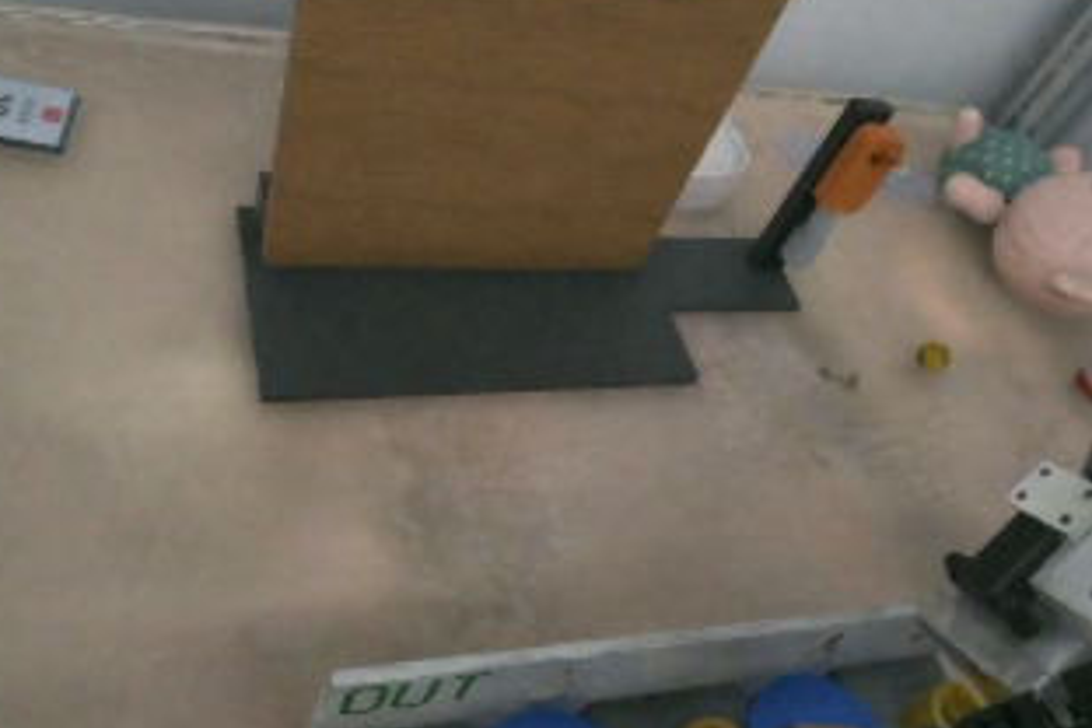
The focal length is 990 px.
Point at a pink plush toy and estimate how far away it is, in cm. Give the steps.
Position in the image: (1079, 218)
Endpoints: (1011, 287), (1091, 171)
Apparent size = √((1091 − 1011)² + (287 − 171)²) = 141 px
Actual size ≈ 10.0 cm
Distance = focal length × actual size / apparent size = 990 × 10.0 / 141 = 70.2 cm
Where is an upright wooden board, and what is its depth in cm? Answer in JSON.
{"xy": [488, 159], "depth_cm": 51.1}
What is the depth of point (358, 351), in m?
0.515
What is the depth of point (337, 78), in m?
0.446
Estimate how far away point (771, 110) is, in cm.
83.3
